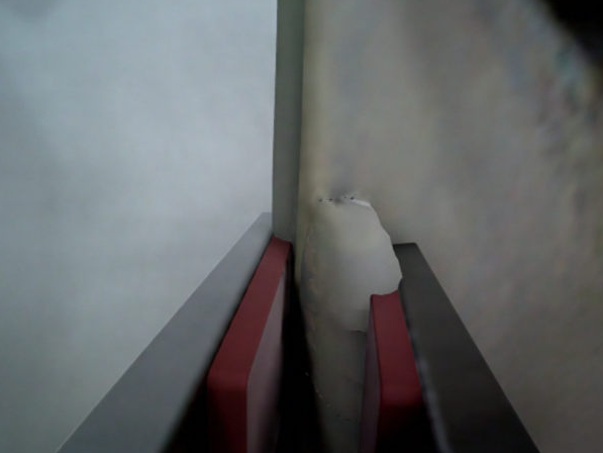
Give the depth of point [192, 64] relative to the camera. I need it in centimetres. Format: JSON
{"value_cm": 25.1}
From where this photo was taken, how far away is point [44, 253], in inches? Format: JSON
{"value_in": 9.0}
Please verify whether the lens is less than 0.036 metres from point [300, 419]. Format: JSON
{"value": false}
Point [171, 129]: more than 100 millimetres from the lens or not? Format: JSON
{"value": true}
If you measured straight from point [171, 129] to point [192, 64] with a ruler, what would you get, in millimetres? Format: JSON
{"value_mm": 38}
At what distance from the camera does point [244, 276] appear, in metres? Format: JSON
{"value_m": 0.050}
